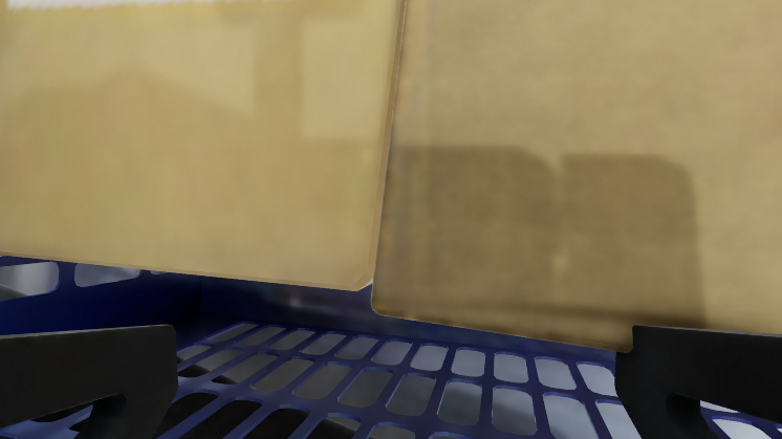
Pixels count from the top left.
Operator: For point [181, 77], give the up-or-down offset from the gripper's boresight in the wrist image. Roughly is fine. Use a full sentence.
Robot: In the gripper's frame, point [181, 77] sits relative to its pointing line, up or down, at 7 cm up.
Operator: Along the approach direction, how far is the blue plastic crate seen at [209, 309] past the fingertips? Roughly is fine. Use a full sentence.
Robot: Ignoring sideways offset, the blue plastic crate seen at [209, 309] is ahead of the fingertips along the gripper's axis by 20 cm.
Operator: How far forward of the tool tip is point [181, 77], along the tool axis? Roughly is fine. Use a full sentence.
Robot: Counting only the direction the gripper points, point [181, 77] is ahead of the jaw tips by 5 cm.
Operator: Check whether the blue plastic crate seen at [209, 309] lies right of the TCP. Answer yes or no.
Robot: No.
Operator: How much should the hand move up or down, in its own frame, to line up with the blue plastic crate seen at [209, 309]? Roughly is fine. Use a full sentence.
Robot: The gripper's vertical error to the blue plastic crate seen at [209, 309], expressed in its own frame, is 7 cm down.
